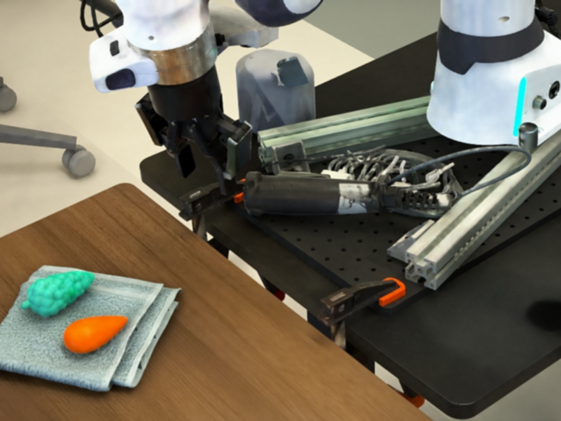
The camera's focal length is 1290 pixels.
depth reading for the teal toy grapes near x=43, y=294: 1.41 meters
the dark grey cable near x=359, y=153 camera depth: 1.62 meters
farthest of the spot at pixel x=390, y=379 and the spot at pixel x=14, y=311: The spot at pixel x=390, y=379
